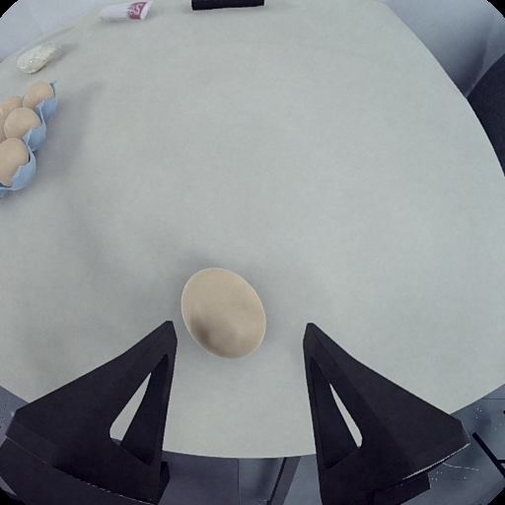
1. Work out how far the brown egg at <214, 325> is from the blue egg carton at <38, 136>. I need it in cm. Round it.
About 26 centimeters
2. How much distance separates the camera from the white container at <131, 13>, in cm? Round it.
About 22 centimeters
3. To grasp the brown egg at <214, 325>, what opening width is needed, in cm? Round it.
About 5 centimeters
